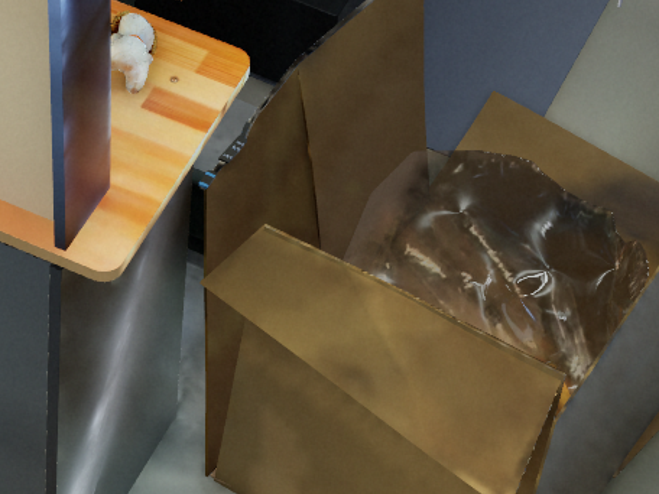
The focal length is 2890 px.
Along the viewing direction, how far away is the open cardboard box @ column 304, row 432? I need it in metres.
Around 2.9 metres.
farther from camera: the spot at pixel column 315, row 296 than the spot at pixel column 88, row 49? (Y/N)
Y.
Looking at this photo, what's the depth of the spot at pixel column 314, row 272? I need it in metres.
Around 2.7 metres.
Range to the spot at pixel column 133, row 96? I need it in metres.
Around 2.5 metres.
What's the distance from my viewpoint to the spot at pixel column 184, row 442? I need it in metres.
Around 3.0 metres.
